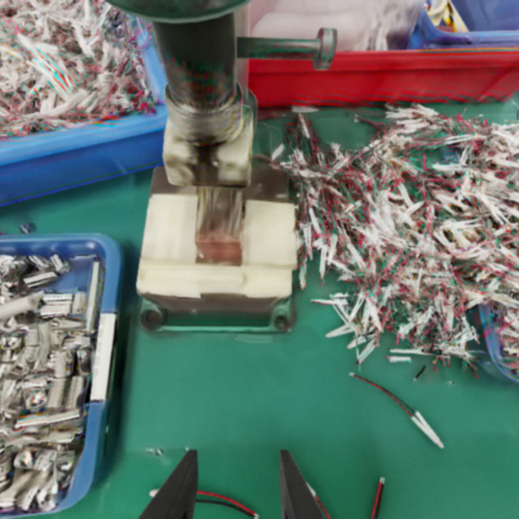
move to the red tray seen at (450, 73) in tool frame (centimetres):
right 19, up 22, forward 18
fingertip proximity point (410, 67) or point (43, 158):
point (43, 158)
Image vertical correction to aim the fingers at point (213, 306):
up
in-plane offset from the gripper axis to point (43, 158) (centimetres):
left 14, up 13
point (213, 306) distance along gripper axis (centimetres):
9
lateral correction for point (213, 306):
left
